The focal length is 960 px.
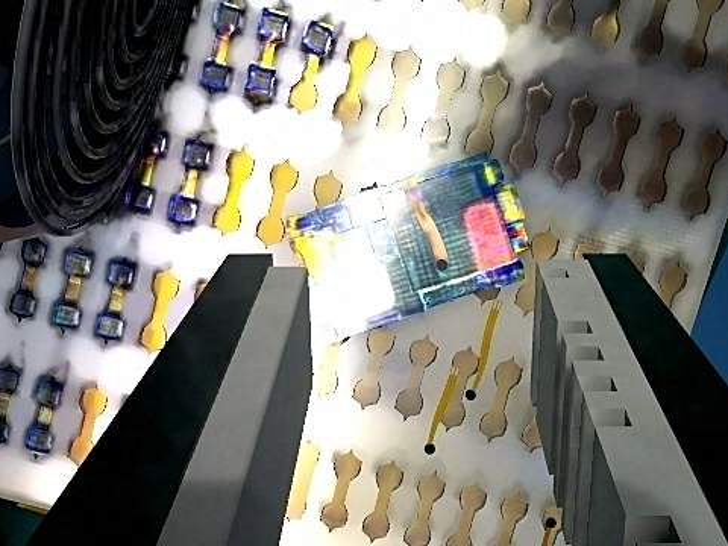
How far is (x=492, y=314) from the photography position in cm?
32.2

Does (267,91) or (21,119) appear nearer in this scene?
(21,119)

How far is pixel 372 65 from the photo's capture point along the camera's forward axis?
314mm

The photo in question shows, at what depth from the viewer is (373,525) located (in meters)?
0.338

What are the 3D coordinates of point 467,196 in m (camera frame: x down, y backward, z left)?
(-0.025, -0.314, -0.034)

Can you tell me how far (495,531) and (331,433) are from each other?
6.7cm

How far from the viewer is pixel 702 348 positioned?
1119mm

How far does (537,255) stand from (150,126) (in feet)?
0.447

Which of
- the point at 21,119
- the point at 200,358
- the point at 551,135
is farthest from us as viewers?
the point at 551,135

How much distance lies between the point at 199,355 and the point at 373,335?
0.270 meters

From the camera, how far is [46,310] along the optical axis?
1.083 feet

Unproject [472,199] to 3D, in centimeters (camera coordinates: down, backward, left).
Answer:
(-2.4, -31.4, -3.6)

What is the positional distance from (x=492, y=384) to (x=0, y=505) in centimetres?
18.2

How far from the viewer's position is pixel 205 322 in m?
0.065

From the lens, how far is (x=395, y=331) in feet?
1.068

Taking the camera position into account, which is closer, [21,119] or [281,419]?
[281,419]

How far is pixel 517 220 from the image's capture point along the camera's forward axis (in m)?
0.315

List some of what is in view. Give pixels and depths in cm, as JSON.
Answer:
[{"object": "rectangular multicoloured slab", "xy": [354, 254], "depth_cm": 31.9}, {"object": "yellow strip", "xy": [454, 375], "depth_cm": 32.6}]
